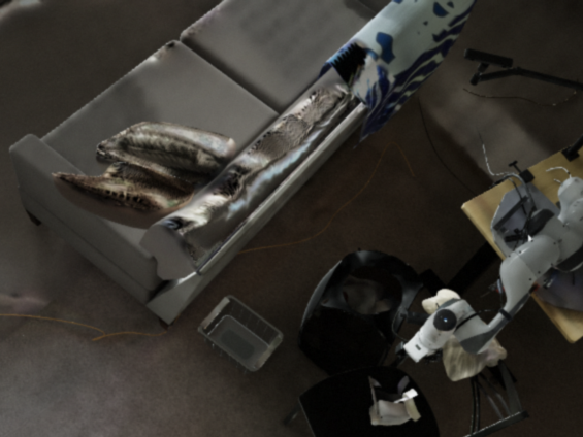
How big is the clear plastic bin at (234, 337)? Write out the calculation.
True span ≈ 31.2 cm
Edges: (210, 312), (268, 356)
Span in pixels = √((268 - 210)² + (356 - 312)²) = 73 px
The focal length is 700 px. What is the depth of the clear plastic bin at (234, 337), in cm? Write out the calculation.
Depth = focal length · true span / span in pixels = 700 · 31.2 / 73 = 299.2 cm
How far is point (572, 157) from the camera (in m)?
3.038
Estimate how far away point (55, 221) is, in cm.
295.1
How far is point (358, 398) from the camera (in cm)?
264.4
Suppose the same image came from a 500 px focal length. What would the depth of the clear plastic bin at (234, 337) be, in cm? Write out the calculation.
Depth = focal length · true span / span in pixels = 500 · 31.2 / 73 = 213.7 cm
